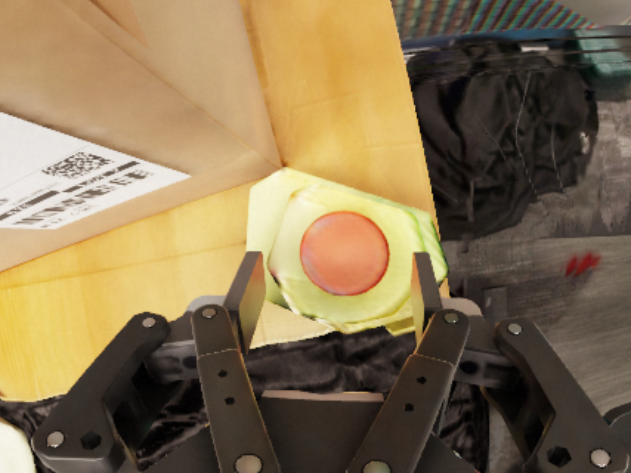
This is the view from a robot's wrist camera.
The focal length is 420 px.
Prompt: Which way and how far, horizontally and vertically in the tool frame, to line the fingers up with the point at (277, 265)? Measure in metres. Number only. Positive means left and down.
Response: +0.033, +0.024

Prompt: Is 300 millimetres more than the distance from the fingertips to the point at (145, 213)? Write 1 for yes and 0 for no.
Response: 1

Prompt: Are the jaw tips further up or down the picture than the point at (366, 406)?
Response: up

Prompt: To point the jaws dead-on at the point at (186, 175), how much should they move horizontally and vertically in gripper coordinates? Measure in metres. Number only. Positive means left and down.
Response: +0.081, -0.021

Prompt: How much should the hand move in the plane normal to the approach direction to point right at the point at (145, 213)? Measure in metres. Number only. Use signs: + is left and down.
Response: +0.144, +0.028

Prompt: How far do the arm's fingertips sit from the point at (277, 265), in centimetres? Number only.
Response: 5.6

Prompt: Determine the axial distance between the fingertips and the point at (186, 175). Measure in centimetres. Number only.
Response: 5.2

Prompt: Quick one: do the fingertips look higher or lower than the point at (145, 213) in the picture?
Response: lower

